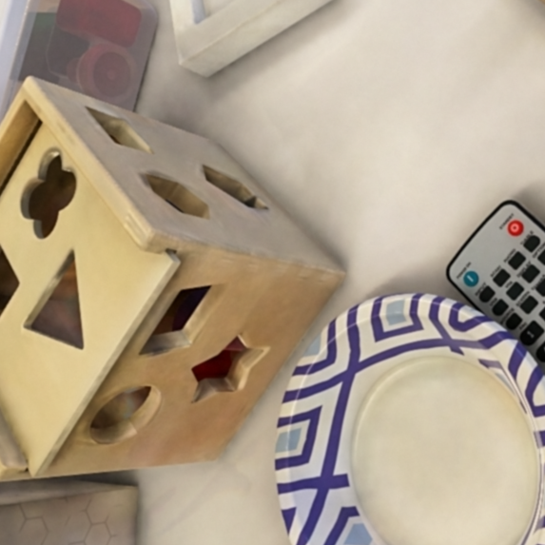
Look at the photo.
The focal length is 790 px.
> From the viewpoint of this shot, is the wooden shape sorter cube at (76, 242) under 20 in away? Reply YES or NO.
YES
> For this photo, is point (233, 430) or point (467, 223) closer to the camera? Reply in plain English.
Of point (233, 430) and point (467, 223), the camera is closer to point (467, 223).
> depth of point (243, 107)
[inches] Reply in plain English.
The camera depth at point (243, 107) is 19.5 in.
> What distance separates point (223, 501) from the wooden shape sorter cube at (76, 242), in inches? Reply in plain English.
The segment joining point (223, 501) and the wooden shape sorter cube at (76, 242) has a length of 7.2 in.
